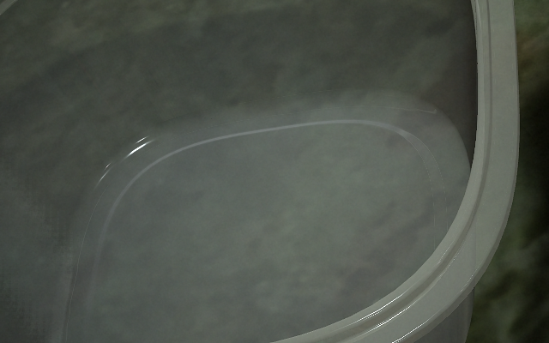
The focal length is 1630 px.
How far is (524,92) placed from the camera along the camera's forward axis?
536mm

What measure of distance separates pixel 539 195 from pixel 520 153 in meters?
0.018

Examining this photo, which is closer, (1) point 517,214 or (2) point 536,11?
(1) point 517,214

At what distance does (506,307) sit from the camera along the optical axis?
48.6 centimetres

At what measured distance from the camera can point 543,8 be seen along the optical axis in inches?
21.95

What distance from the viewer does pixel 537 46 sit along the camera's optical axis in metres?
0.547

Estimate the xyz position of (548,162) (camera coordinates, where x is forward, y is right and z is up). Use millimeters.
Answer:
(515, 87, 3)

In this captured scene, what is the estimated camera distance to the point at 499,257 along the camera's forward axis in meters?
0.498

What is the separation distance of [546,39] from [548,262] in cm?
9.2

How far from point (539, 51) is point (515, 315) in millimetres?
106

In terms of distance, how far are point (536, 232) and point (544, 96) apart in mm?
55

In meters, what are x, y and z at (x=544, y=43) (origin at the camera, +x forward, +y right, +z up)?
(0.547, 0.091, 0.043)

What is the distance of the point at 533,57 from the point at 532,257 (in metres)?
0.083

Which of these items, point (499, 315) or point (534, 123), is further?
point (534, 123)

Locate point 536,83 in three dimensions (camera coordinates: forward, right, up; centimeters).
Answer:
(53.7, 8.7, 2.9)

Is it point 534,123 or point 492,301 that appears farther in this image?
point 534,123

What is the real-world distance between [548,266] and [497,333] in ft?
0.089

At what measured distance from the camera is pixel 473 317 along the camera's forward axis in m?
0.487

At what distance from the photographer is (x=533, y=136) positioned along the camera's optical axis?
52.3cm

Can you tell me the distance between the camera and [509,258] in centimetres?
49.6

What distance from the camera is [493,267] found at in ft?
1.628
